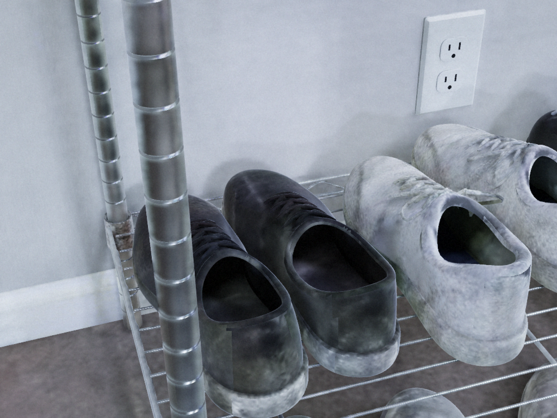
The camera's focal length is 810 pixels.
The camera depth at the white trainer seen at x=468, y=269 is 646 mm.
Seen from the camera, the point at x=135, y=105 lies at a depth of 369 mm.
The point at x=94, y=16 appears at a camera distance of 723 mm.
The wire shoe rack seen at x=159, y=145 is at a depth of 375 mm.
Measured from the camera, the point at x=436, y=29 is 890 mm away.
In this photo, of the point at x=545, y=240 and the point at x=431, y=31, the more distant one is the point at x=431, y=31.
Measured in 3D, the distance from the point at x=407, y=170 to the white trainer seen at x=468, y=269 is 192 mm.
